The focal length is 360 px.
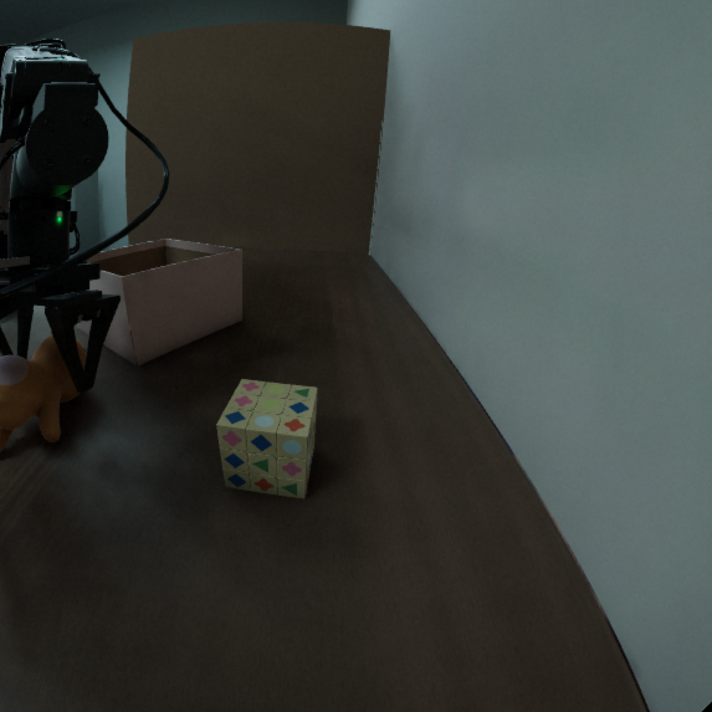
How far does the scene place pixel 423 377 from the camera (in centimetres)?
40.0

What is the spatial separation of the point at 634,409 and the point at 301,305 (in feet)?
1.628

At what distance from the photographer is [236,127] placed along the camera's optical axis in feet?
2.730

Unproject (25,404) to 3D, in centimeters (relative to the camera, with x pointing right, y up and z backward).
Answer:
(-25.4, -4.1, -19.4)

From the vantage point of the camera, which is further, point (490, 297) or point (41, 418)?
point (490, 297)

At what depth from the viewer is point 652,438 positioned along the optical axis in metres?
0.146

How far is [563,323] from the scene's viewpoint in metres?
0.233

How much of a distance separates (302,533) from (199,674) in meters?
0.107

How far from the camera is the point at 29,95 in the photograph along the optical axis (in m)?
0.135

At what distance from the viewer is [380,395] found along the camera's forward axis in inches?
14.04

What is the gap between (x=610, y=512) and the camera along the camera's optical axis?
0.551ft

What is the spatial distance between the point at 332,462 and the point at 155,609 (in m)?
0.163

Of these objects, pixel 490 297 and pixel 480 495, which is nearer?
pixel 480 495

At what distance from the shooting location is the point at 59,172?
0.140 m

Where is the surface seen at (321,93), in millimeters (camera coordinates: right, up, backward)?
(-84, 724, -811)

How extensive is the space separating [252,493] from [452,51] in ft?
1.932

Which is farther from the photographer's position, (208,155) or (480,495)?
(208,155)
